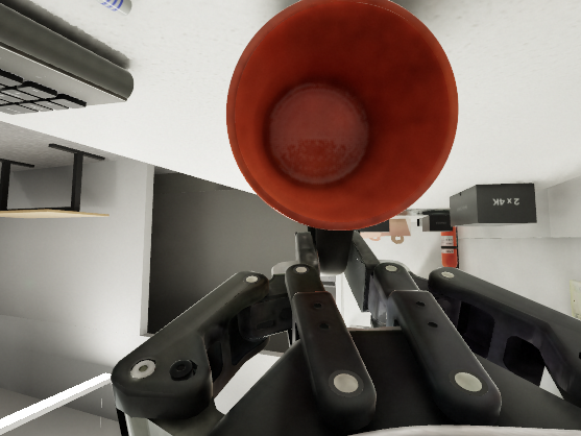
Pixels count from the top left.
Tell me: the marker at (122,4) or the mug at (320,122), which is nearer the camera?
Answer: Looks like the marker.
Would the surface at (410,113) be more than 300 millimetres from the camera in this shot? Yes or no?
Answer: no
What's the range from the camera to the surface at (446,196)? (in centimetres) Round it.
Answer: Maybe 86 centimetres.
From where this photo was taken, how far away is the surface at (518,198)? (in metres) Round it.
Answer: About 0.64 metres from the camera.
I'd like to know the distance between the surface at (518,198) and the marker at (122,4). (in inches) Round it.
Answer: Close to 28 inches.
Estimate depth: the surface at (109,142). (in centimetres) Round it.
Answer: Around 36 centimetres.
